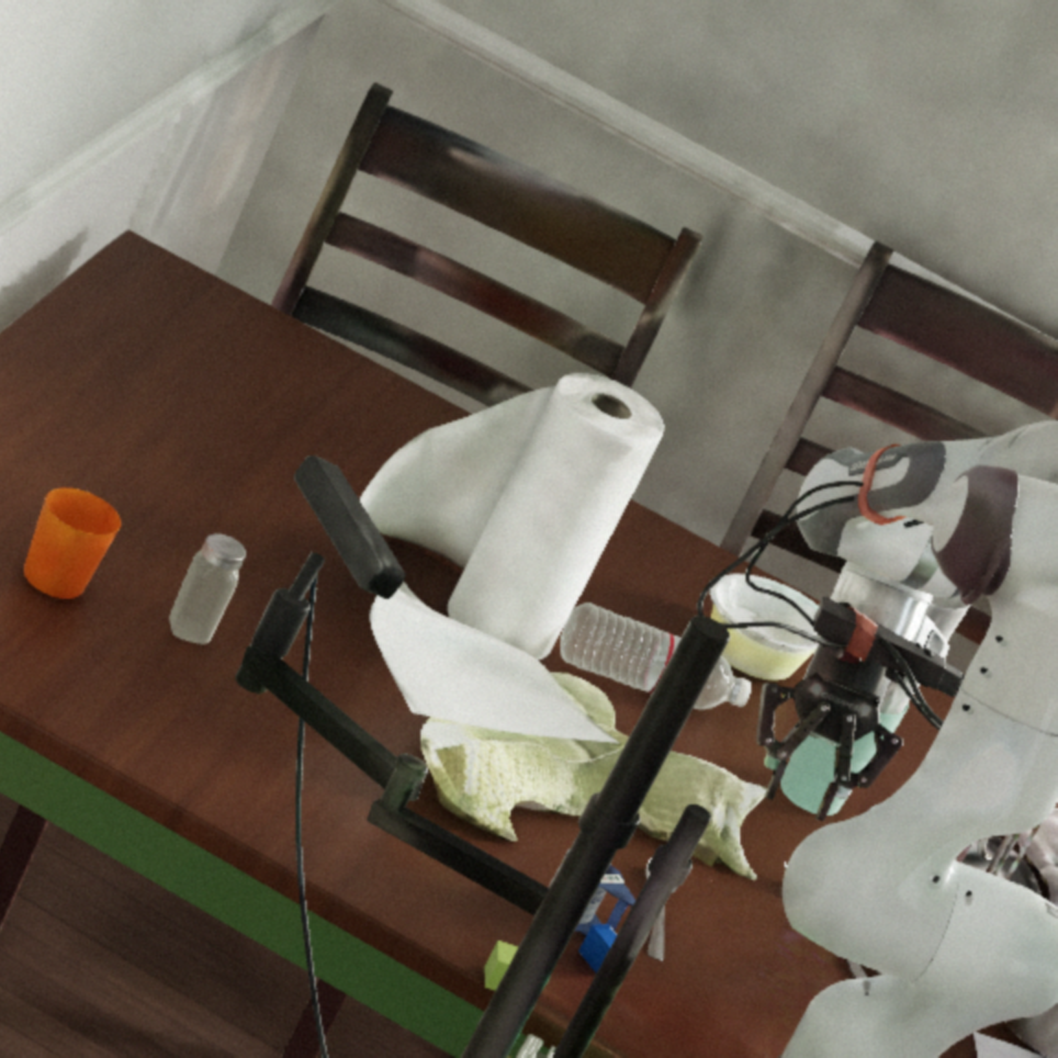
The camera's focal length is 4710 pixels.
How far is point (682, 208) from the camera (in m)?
5.602
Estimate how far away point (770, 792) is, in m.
4.423
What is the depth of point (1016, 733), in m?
3.849
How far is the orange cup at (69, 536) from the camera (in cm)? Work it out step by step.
True size: about 10.7 cm
Opposite edges: (43, 591), (91, 494)
Apparent size = sqrt((91 - 43)^2 + (591 - 494)^2) = 108 px
Depth = focal length * true size / apparent size = 4710 * 10.7 / 108 = 466.6 cm
